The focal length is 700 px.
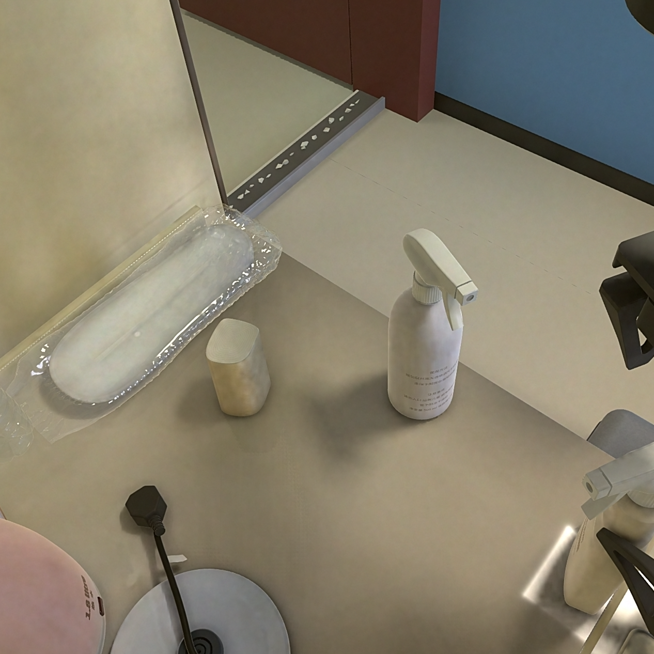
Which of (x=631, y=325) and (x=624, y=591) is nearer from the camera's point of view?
(x=631, y=325)

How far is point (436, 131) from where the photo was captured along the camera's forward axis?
2.240 meters

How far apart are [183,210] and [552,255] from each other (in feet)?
4.314

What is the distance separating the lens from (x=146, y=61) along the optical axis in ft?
2.316

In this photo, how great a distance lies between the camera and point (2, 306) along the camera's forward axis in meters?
0.723

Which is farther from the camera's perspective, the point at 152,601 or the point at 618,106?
the point at 618,106

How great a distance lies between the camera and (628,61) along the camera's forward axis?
1754 mm

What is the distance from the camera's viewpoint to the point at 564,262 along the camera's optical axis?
1891 mm

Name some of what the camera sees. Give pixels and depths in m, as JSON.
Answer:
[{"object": "black power cord", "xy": [149, 512], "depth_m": 0.659}, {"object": "small rounded block", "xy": [233, 389], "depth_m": 0.703}]

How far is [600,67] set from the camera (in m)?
1.816

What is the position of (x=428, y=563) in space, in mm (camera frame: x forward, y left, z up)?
(644, -94, -218)

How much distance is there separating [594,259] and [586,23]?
1.974ft

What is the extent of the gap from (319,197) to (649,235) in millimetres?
1783

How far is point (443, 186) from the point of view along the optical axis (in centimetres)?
209.3

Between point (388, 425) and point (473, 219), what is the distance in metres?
1.391

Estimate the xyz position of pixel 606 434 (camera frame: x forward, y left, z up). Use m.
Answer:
(1.392, -0.557, -0.215)

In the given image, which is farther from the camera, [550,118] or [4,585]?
[550,118]

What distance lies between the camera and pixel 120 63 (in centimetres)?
68.3
